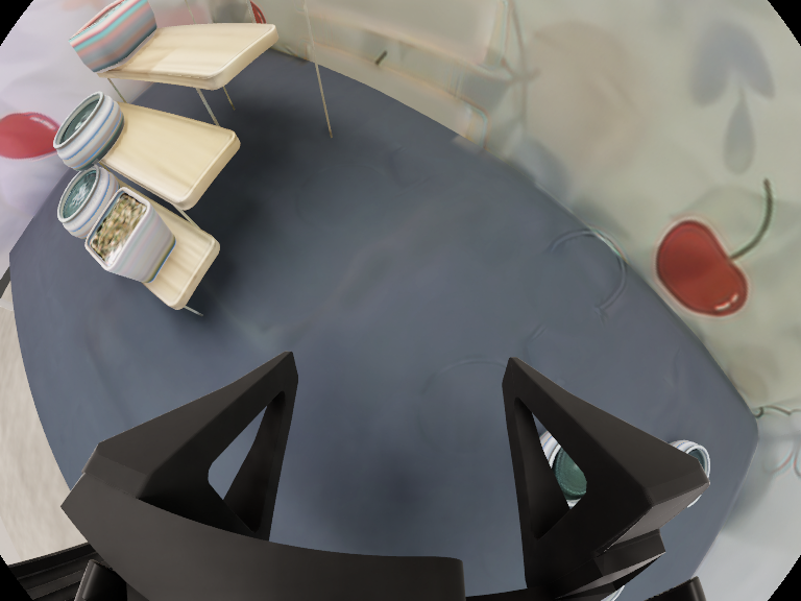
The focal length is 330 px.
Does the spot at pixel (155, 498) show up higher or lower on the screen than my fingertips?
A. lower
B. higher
A.
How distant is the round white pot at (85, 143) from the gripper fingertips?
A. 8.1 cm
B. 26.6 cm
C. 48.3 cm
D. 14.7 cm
B.
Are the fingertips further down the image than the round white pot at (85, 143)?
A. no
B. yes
B.
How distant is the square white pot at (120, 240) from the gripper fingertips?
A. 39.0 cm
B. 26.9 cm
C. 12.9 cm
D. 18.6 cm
D.
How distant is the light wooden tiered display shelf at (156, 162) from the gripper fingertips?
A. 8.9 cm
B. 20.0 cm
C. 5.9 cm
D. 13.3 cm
B.
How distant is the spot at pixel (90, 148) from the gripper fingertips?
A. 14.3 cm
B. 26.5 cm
B.
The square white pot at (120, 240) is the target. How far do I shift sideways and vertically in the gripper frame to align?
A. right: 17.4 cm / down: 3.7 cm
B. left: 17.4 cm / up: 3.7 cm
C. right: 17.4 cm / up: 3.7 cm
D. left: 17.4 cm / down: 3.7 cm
B.
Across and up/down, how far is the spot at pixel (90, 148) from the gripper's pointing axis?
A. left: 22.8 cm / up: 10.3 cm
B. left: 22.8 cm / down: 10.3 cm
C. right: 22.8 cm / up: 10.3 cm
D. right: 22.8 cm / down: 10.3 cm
A.
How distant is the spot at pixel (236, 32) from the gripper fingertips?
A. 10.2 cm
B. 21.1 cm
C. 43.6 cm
B.
